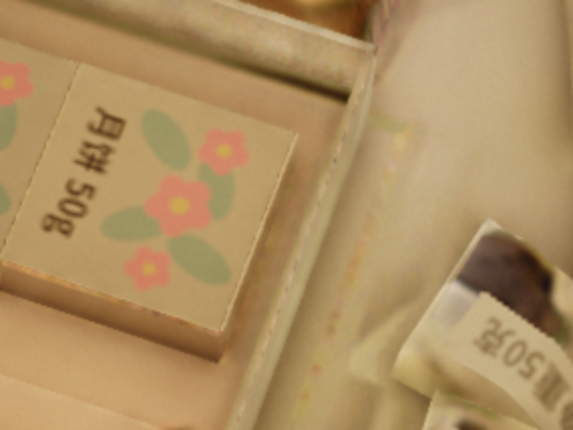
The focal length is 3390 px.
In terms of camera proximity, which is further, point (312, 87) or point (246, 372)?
point (312, 87)

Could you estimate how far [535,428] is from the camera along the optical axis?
1.259 metres

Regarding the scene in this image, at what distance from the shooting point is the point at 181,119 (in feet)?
4.175

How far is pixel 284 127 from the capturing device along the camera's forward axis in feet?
4.273

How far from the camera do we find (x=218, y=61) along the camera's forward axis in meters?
1.313

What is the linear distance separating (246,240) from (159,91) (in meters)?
0.069

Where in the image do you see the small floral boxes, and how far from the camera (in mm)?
[179,207], 1257 mm

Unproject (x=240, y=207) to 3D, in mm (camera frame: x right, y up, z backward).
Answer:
(-17, 3, -1258)

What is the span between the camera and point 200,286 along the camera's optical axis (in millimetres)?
1244

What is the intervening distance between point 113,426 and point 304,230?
3.99 inches

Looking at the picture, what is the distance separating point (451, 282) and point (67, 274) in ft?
0.477

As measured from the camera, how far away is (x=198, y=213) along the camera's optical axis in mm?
1256

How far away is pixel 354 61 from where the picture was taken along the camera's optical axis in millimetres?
1291

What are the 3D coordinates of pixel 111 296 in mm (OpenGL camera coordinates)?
(-64, -30, -1242)

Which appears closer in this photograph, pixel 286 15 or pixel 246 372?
pixel 246 372

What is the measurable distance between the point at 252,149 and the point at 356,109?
0.142ft

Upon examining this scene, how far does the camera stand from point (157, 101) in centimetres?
127.5
